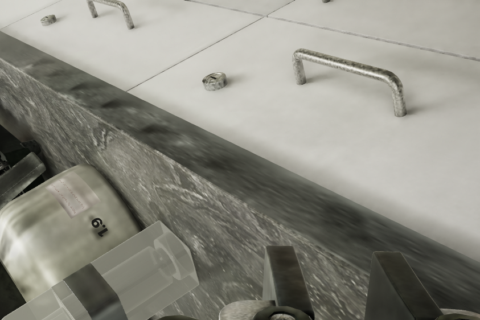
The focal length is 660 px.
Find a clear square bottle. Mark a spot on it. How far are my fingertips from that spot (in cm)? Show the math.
Where the fingertips would meet: pixel (330, 281), depth ≈ 17.1 cm
Clear square bottle: pixel (114, 282), depth ≈ 51.1 cm
Forward = object depth − fingertip depth = 51.1 − 17.1 = 34.0 cm
Right of the fingertips ≈ -9.4 cm
Down from the fingertips ≈ 3.3 cm
Straight-line distance = √(forward² + right² + down²) = √(34.0² + (-9.4)² + 3.3²) = 35.4 cm
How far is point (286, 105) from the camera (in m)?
0.486
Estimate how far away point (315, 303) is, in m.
0.373
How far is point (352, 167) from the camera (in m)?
0.398
